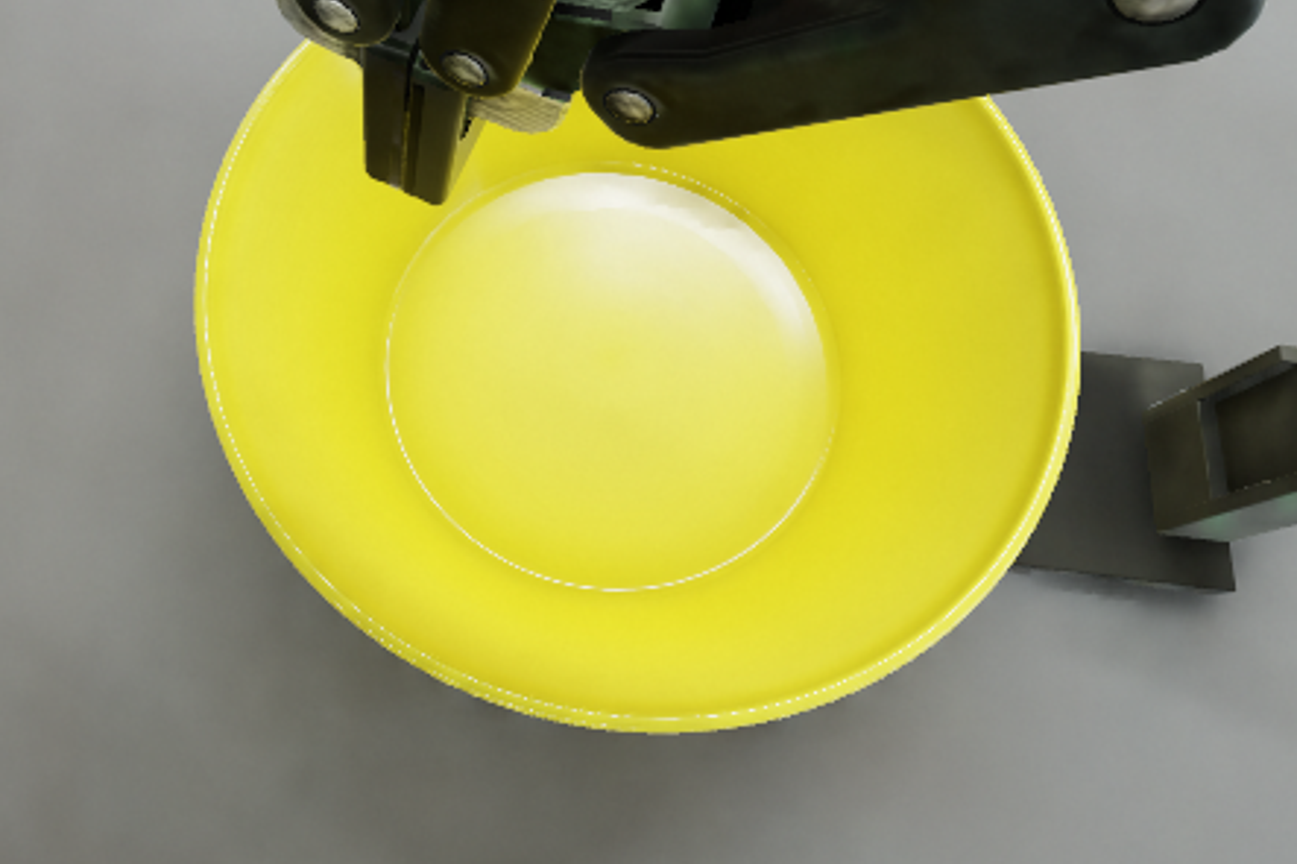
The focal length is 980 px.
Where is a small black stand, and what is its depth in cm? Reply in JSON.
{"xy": [1225, 478], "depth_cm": 22.2}
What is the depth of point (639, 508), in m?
0.239
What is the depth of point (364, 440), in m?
0.230
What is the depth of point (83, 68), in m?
0.291
